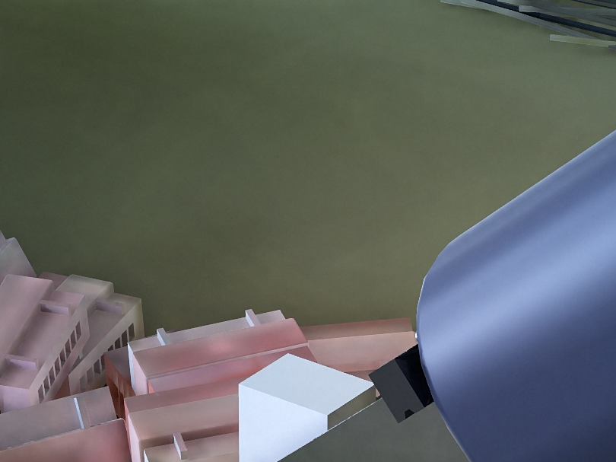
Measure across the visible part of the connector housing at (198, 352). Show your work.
True size ≈ 3.2 cm
Edge pixels: (130, 367), (302, 331)
Apparent size = sqrt((302 - 130)^2 + (367 - 331)^2) = 176 px
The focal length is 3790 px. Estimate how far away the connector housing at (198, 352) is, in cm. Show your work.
Depth = focal length * true size / apparent size = 3790 * 3.2 / 176 = 68.9 cm
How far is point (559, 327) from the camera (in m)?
0.445
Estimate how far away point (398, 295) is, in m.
0.753
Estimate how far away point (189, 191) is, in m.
0.791
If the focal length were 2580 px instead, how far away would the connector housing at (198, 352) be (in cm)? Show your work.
Depth = focal length * true size / apparent size = 2580 * 3.2 / 176 = 46.9 cm
